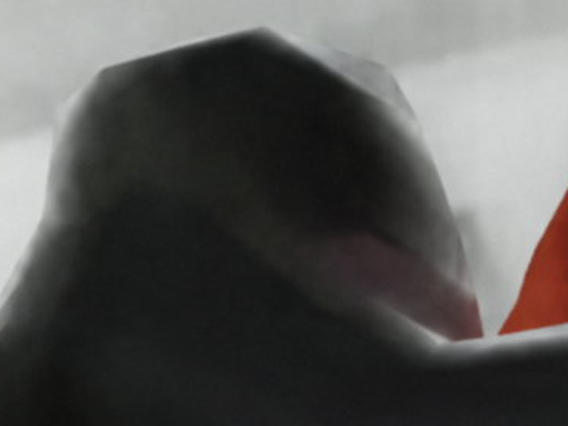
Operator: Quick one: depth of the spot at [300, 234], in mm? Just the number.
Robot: 994
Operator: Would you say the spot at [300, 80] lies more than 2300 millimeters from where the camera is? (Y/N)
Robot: N
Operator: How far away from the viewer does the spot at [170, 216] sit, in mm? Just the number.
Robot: 996
